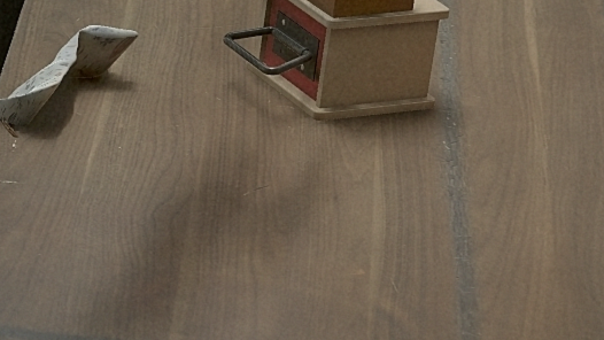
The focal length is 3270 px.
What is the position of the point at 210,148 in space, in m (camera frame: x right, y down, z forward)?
(-0.091, -0.021, 3.263)

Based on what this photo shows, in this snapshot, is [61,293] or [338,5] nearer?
[61,293]

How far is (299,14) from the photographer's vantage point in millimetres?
3396

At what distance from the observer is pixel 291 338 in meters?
2.896

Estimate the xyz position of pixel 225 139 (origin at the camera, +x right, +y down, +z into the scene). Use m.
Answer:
(-0.077, -0.031, 3.290)

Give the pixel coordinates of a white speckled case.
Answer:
(28, 101)

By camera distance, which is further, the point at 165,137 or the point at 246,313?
the point at 165,137

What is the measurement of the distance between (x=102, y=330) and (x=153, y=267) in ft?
0.481

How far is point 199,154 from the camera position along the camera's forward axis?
3246 mm

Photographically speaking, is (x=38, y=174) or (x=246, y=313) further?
(x=38, y=174)

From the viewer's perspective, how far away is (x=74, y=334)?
2.846 metres

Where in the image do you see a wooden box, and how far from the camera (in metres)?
(381, 83), 3.399 metres

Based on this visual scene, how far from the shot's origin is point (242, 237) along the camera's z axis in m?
3.079

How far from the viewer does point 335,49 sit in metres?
3.349

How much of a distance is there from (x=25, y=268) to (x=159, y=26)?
0.652m

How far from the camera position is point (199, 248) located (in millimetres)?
3043

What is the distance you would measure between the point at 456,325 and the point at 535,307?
0.097m

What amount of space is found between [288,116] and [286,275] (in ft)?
1.260

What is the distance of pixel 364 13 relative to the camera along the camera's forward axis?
3345 mm
